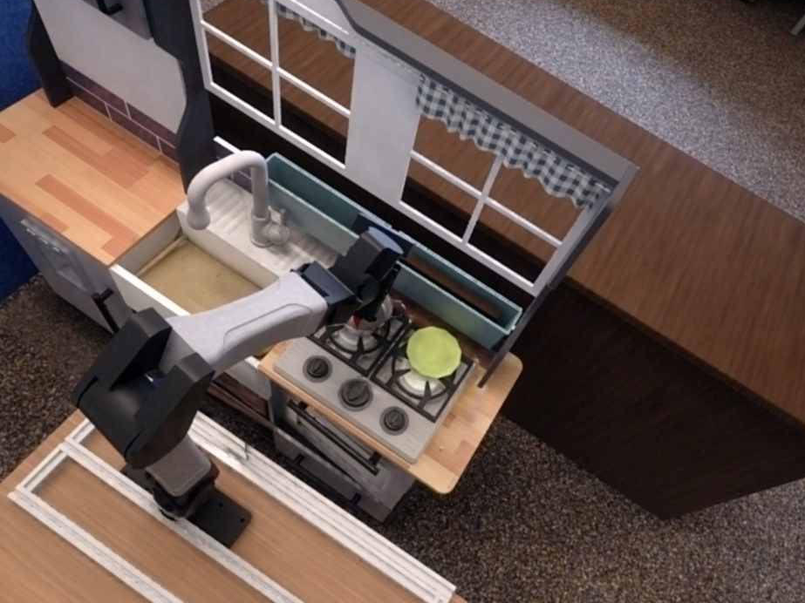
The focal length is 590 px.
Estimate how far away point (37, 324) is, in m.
1.473
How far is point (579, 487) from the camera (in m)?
1.566
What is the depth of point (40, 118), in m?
1.144
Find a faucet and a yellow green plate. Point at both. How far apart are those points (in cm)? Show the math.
Faucet: at (198, 205), depth ~ 89.5 cm
Yellow green plate: at (433, 351), depth ~ 104.1 cm
Gap in the image plane ~ 42.5 cm
Depth gap = 104.1 - 89.5 = 14.6 cm
Total distance = sqrt(gap in the image plane**2 + depth gap**2) = sqrt(42.5**2 + 14.6**2) = 44.9 cm
